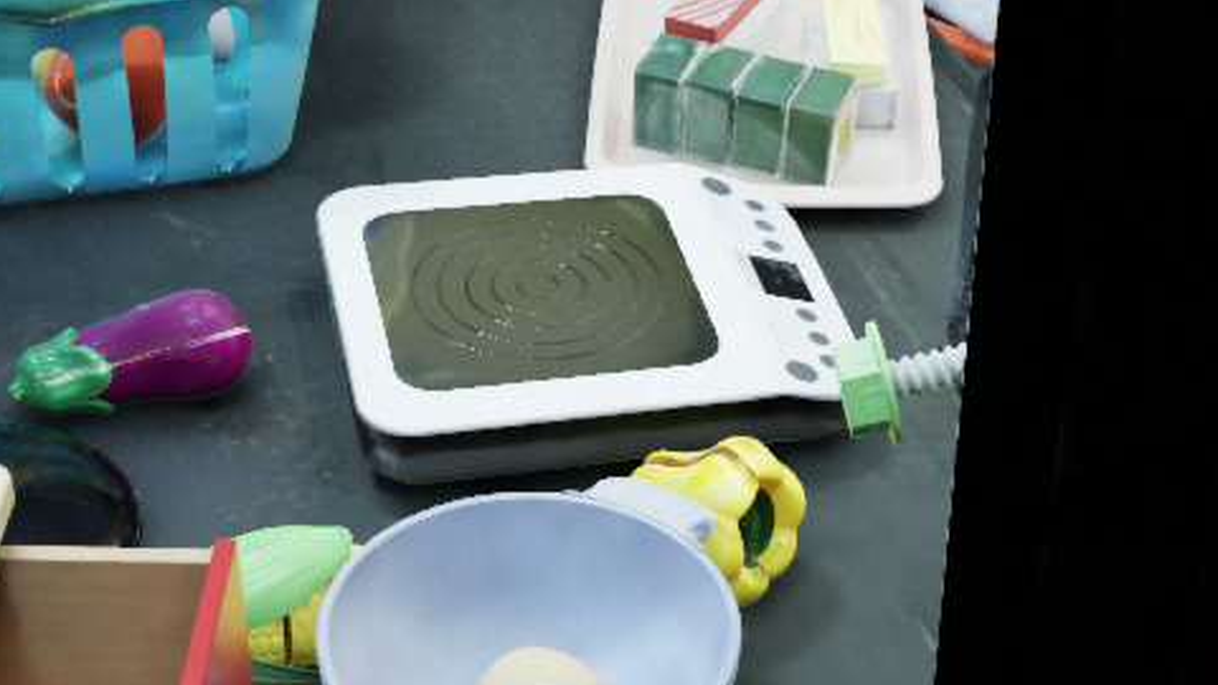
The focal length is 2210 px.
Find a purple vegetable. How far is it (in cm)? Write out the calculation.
Location: (82, 351)
Endpoints: (17, 364), (232, 304)
Apparent size = √((232 − 17)² + (364 − 304)²) = 223 px
True size ≈ 7.3 cm
Depth = focal length × true size / apparent size = 2210 × 7.3 / 223 = 72.3 cm
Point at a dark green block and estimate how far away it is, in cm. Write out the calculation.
Location: (666, 67)
Endpoints: (648, 149), (677, 36)
Apparent size = √((677 − 648)² + (149 − 36)²) = 117 px
True size ≈ 5.0 cm
Depth = focal length × true size / apparent size = 2210 × 5.0 / 117 = 94.4 cm
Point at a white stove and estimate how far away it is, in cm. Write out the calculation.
Location: (696, 280)
Endpoints: (338, 341), (829, 284)
Apparent size = √((829 − 338)² + (341 − 284)²) = 494 px
True size ≈ 18.6 cm
Depth = focal length × true size / apparent size = 2210 × 18.6 / 494 = 83.2 cm
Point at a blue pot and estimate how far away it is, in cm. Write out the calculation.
Location: (419, 574)
Endpoints: (317, 663), (737, 663)
Apparent size = 737 − 317 = 420 px
True size ≈ 12.0 cm
Depth = focal length × true size / apparent size = 2210 × 12.0 / 420 = 63.1 cm
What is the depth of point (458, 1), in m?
1.036
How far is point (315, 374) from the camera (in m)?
0.806
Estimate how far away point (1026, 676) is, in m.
0.298
